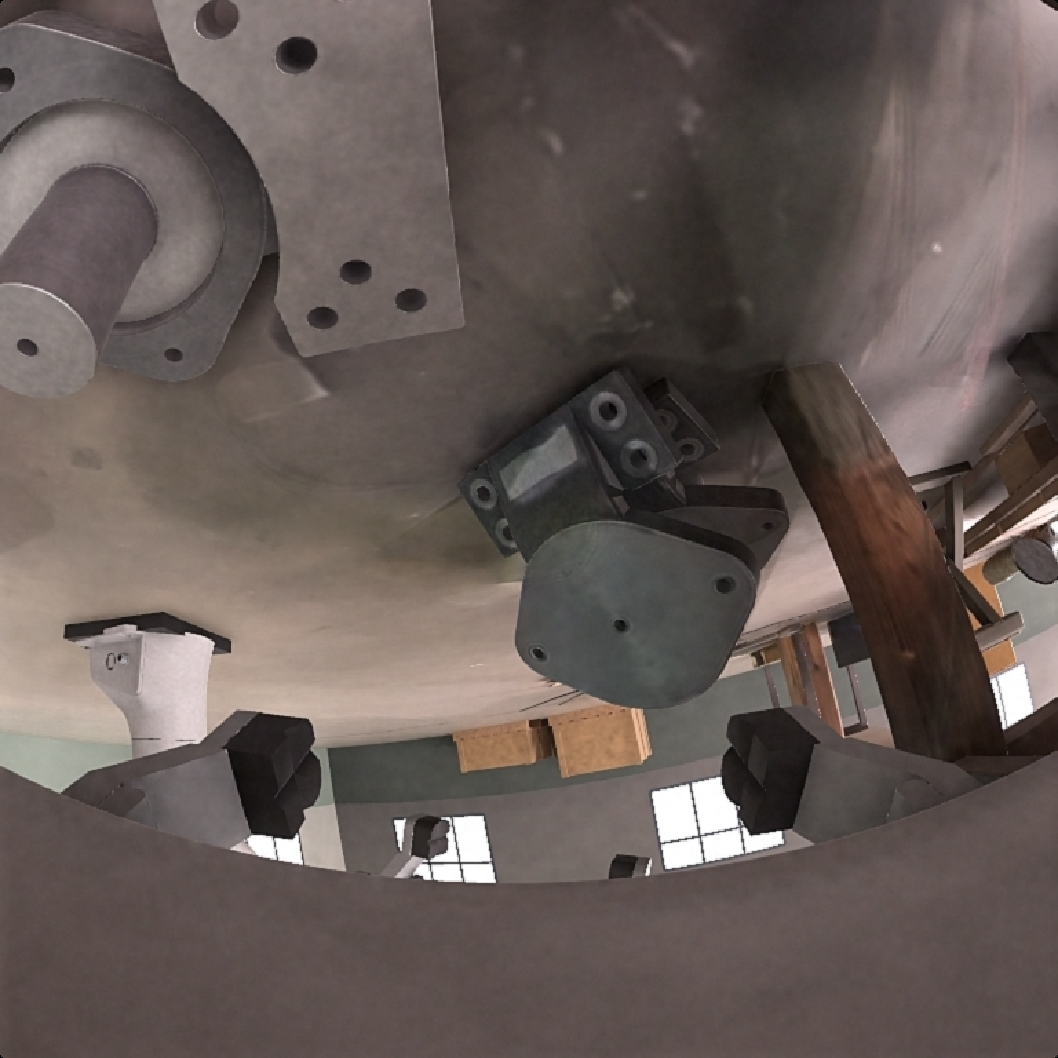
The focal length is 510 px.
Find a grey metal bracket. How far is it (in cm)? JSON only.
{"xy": [649, 613], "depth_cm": 29.1}
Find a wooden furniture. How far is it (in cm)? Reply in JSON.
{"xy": [854, 455], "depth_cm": 26.6}
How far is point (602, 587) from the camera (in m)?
0.30
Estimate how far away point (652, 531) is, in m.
0.27
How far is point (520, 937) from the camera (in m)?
0.03
